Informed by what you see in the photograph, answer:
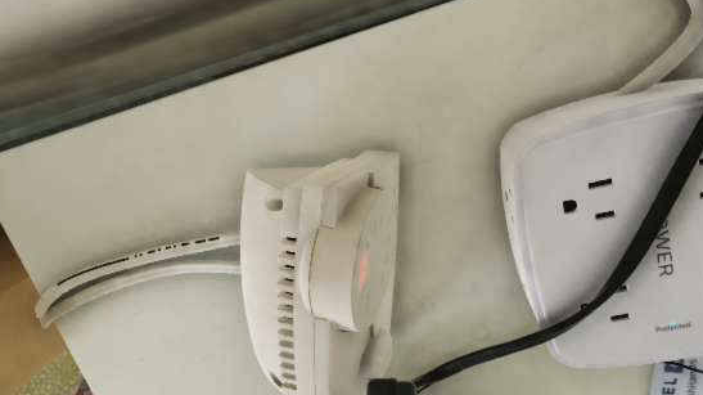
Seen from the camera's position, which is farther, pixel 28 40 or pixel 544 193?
pixel 28 40

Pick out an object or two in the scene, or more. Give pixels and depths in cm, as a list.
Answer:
- black power cable (692, 146): 15.2 cm
- white electric blanket control (320, 254): 15.7 cm

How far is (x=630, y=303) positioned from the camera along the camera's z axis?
0.18m

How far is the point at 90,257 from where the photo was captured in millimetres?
262

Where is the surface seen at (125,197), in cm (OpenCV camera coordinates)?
(-11.4, -0.1, 24.8)

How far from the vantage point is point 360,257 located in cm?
15.9

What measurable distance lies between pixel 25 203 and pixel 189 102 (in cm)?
10.9

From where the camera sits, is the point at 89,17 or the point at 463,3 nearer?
the point at 463,3

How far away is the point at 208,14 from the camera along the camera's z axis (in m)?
0.32

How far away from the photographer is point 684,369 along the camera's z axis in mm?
229

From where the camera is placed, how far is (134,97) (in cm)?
87.1

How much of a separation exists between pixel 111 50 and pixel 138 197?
159 millimetres

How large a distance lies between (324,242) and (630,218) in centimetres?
11.5

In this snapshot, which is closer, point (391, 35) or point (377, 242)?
point (377, 242)

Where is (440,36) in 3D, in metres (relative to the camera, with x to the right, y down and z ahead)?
(0.039, -0.070, 0.200)

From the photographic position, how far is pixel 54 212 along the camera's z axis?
0.26m

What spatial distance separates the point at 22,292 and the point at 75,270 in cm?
5.2

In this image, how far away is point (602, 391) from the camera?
24.3cm
